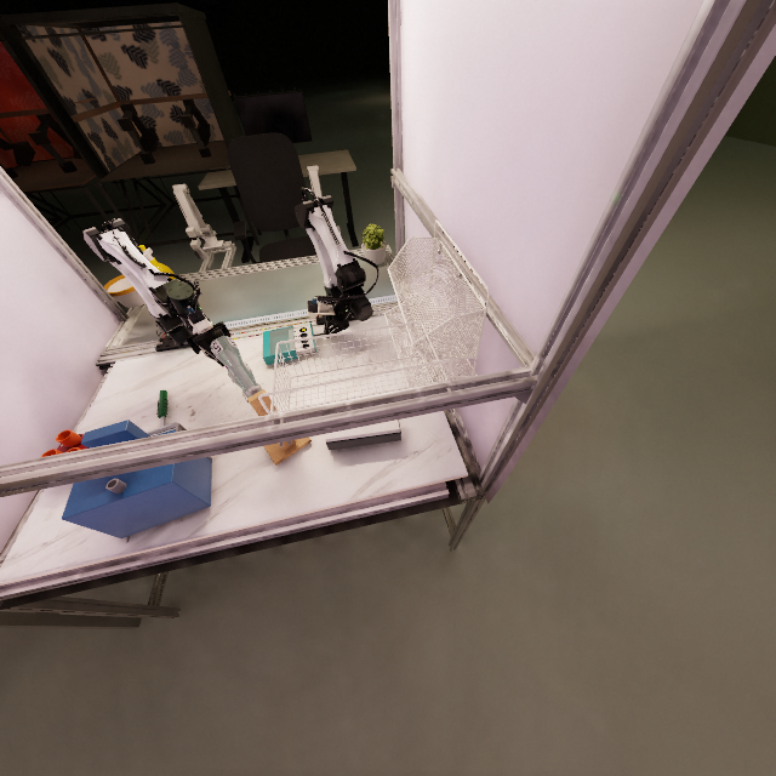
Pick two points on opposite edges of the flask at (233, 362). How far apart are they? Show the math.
Physical size ≈ 13.0 cm
Edge pixels: (217, 338), (250, 387)
Size in pixels = √((250 - 217)² + (387 - 338)²) = 59 px
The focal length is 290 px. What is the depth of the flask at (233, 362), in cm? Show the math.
Depth = focal length × physical size / size in pixels = 290 × 13.0 / 59 = 63.9 cm
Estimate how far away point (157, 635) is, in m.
1.16
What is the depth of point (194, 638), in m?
1.15
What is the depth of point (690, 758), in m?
0.90
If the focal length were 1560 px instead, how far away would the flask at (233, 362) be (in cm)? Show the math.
Depth = focal length × physical size / size in pixels = 1560 × 13.0 / 59 = 343.7 cm
